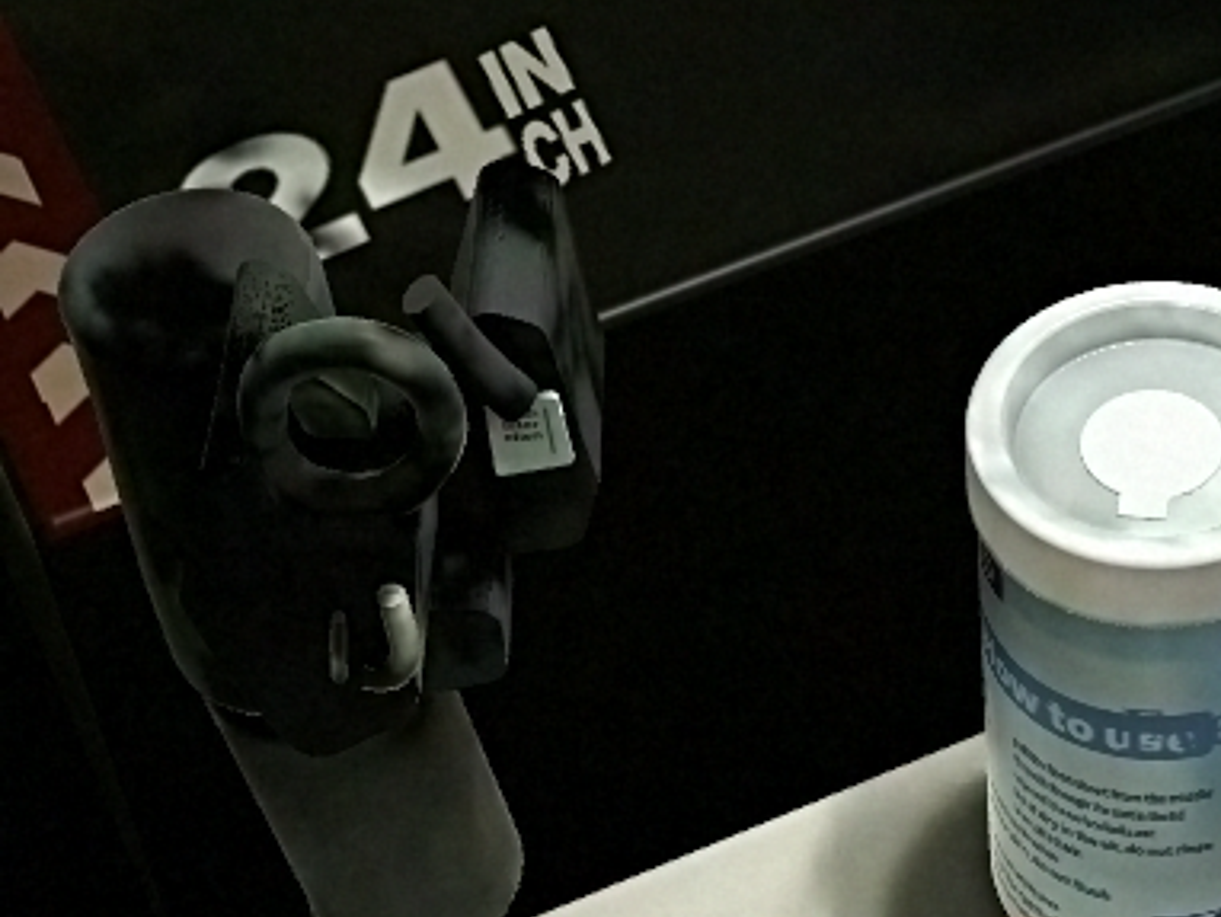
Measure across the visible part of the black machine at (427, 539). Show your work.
True size ≈ 12.8 cm
Opposite edges: (160, 623), (597, 486)
Size in the image = √((597 − 160)² + (623 − 486)²) = 458 px
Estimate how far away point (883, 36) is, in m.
2.116
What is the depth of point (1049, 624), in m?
1.157
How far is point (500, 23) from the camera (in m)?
2.135
